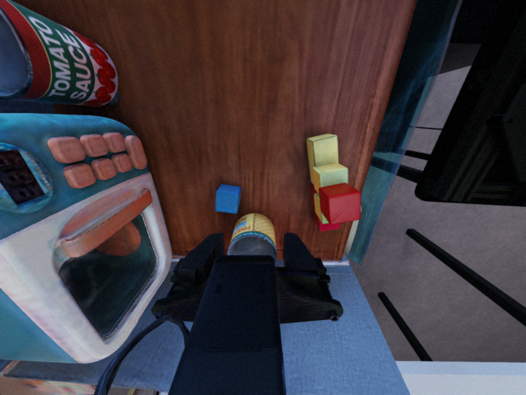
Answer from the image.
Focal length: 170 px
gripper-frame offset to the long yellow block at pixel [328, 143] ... right 0.082 meters, up 0.071 meters and forward 0.075 meters
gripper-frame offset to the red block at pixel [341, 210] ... right 0.081 meters, up 0.019 meters and forward 0.015 meters
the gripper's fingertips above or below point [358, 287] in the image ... above
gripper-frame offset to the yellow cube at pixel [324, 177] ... right 0.072 meters, up 0.041 meters and forward 0.045 meters
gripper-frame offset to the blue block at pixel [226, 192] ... left 0.039 meters, up 0.012 meters and forward 0.077 meters
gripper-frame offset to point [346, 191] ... right 0.086 meters, up 0.035 meters and forward 0.023 meters
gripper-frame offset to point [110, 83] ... left 0.156 meters, up 0.132 meters and forward 0.093 meters
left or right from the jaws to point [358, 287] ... right
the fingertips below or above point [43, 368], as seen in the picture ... above
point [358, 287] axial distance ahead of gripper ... 0.169 meters
